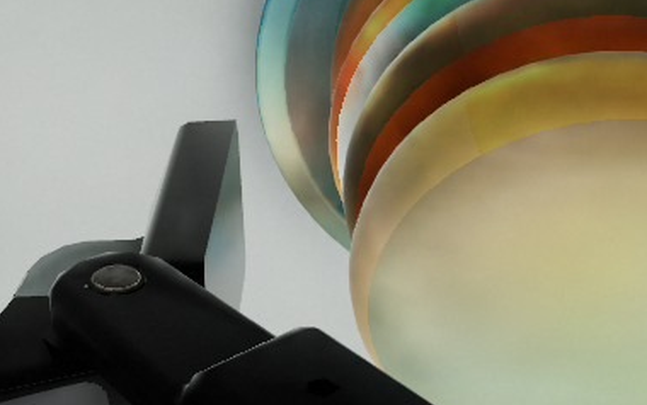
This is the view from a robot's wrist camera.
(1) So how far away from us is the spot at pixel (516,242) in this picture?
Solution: Roughly 14.8 cm
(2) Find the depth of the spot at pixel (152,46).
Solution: Roughly 21.4 cm
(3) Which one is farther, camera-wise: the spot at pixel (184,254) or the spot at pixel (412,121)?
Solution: The spot at pixel (412,121)
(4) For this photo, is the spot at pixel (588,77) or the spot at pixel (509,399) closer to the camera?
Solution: The spot at pixel (588,77)
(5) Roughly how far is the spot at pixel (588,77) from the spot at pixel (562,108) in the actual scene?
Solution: Roughly 0.5 cm
